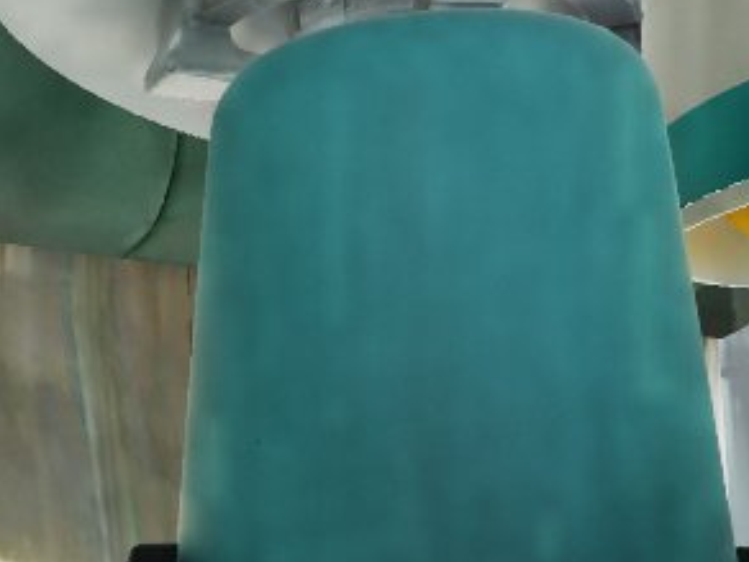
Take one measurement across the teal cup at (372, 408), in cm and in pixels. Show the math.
Actual span ≈ 6.2 cm
Edge pixels: (184, 437), (705, 357)
Span in the image = √((705 − 184)² + (437 − 357)²) = 527 px
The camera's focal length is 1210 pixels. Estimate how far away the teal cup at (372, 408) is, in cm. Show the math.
Distance from the camera = focal length × actual span / span in the image = 1210 × 6.2 / 527 = 14.2 cm
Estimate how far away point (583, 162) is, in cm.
13.4
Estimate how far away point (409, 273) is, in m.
0.132
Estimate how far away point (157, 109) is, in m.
0.404
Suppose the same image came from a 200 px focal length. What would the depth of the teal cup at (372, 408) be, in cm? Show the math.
Distance from the camera = focal length × actual span / span in the image = 200 × 6.2 / 527 = 2.4 cm
